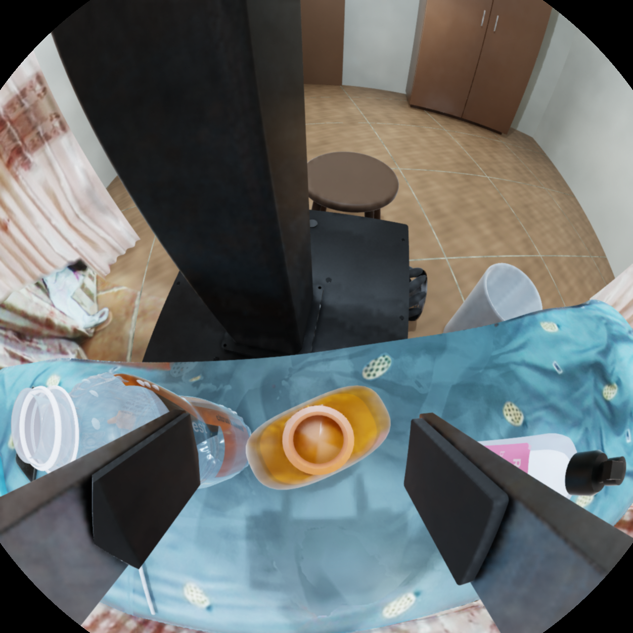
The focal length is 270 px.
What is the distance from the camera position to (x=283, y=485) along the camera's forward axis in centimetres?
9.6

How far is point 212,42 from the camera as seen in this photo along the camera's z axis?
72 millimetres

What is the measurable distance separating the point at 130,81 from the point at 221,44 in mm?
64

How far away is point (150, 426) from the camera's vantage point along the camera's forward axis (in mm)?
53

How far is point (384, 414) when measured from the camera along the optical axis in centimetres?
11.5

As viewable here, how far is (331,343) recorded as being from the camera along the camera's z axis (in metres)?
0.51

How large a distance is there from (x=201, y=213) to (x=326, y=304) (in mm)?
380

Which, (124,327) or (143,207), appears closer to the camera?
(143,207)

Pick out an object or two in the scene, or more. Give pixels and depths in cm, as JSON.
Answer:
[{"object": "orange honey bottle", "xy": [330, 437], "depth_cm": 9.4}]

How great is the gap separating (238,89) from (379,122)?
1870 millimetres

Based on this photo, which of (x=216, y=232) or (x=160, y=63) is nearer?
(x=160, y=63)

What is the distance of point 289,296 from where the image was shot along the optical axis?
1.029 feet

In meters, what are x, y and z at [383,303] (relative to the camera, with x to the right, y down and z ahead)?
(0.139, -0.026, 0.549)

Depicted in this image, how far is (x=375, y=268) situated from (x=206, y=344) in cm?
40.2

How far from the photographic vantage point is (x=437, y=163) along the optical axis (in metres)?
1.24

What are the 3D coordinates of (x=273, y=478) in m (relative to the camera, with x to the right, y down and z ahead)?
(-0.018, 0.066, 0.095)

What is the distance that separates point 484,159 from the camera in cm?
131.4

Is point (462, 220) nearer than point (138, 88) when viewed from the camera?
No
